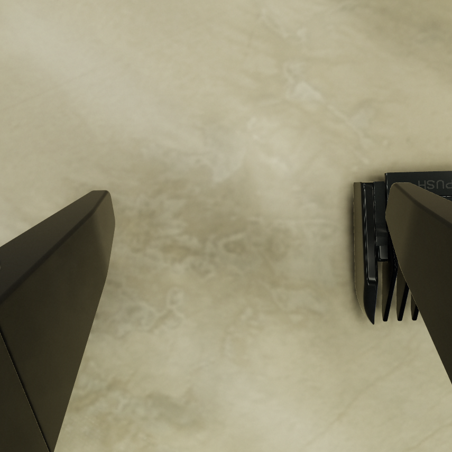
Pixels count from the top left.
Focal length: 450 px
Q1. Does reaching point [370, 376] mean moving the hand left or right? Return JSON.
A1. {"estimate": "right"}

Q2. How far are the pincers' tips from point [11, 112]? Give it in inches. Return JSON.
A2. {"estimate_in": 3.8}

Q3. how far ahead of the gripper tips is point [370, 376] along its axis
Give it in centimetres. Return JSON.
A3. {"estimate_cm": 0.8}

